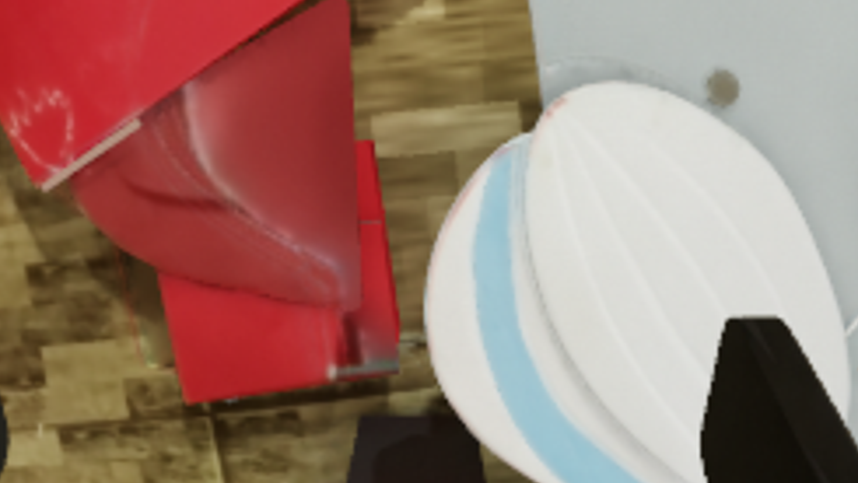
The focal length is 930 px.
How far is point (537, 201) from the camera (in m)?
0.540
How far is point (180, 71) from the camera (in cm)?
90.2
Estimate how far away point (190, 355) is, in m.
0.954
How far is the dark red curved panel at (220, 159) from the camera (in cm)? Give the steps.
True size ≈ 29.0 cm
Endpoints: (84, 166), (356, 153)
Size in pixels = sqrt((356 - 84)^2 + (166 - 153)^2) = 272 px
Depth = focal length * true size / size in pixels = 930 * 29.0 / 272 = 99.2 cm
